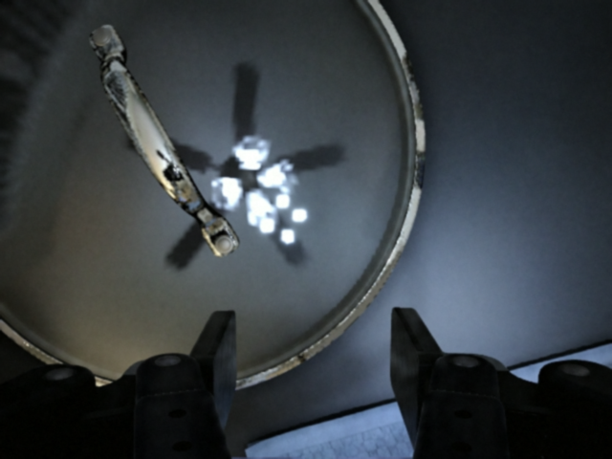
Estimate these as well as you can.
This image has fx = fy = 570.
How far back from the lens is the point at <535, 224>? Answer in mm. That's 304mm.
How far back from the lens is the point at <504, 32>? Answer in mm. That's 302mm.
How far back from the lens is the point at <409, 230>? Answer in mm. That's 290mm.
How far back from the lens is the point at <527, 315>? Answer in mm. That's 304mm.
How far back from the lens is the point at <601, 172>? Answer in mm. That's 304mm.
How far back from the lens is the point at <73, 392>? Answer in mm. That's 98mm.
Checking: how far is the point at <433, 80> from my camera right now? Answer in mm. Looks like 301mm.
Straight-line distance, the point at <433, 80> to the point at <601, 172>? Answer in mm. Around 103mm.
